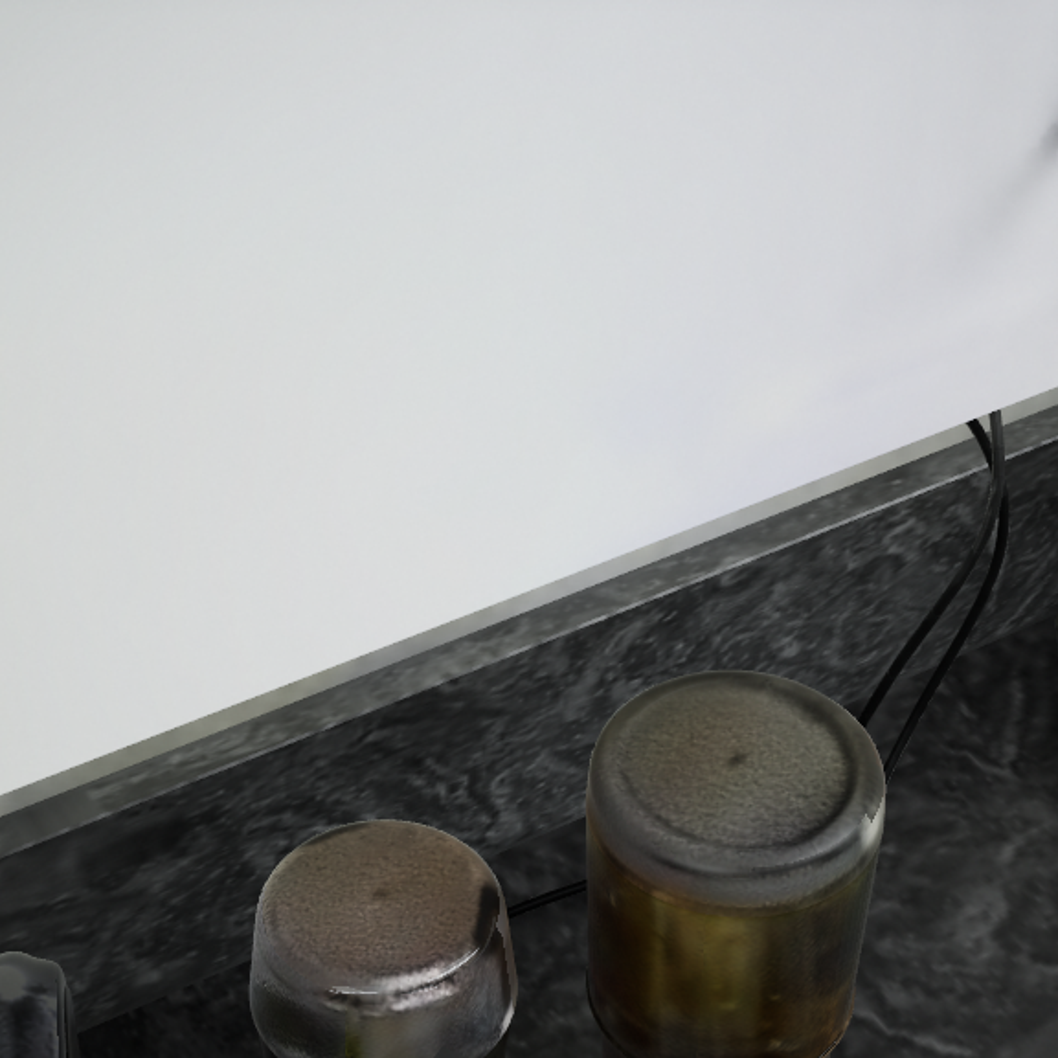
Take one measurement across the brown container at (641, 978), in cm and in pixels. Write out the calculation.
Actual size ≈ 8.6 cm
Edge pixels: (588, 937), (859, 962)
Apparent size = √((859 - 588)² + (962 - 937)²) = 272 px
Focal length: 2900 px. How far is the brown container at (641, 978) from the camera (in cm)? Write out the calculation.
Depth = focal length · actual size / apparent size = 2900 · 8.6 / 272 = 91.7 cm
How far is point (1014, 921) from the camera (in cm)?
112.0
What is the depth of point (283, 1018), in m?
0.879
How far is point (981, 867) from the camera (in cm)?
114.1
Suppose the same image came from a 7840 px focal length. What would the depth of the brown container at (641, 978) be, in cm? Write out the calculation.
Depth = focal length · actual size / apparent size = 7840 · 8.6 / 272 = 247.9 cm
